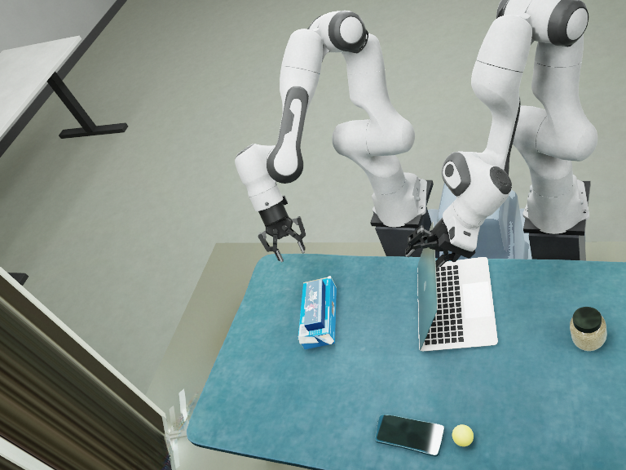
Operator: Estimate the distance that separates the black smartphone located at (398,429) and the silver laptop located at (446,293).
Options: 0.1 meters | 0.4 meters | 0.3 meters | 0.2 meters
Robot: 0.4 meters
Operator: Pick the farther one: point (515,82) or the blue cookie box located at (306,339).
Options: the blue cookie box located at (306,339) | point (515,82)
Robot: the blue cookie box located at (306,339)
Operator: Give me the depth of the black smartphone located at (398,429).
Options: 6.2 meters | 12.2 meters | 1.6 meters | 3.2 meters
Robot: 1.6 meters
